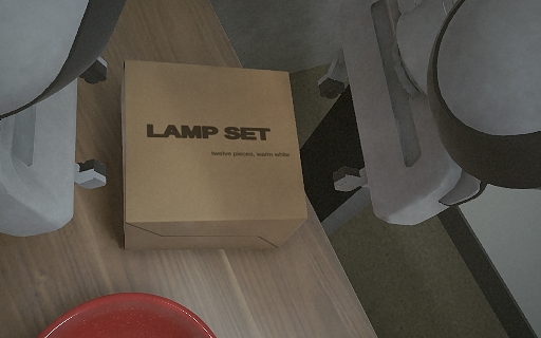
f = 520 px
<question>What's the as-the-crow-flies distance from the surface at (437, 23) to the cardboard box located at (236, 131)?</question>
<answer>19.9 cm</answer>
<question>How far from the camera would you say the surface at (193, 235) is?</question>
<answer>44.9 cm</answer>
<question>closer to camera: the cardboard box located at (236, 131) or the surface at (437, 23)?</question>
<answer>the surface at (437, 23)</answer>
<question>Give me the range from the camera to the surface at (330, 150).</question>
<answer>92.3 cm</answer>
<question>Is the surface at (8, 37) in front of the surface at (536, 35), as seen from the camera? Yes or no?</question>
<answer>yes</answer>
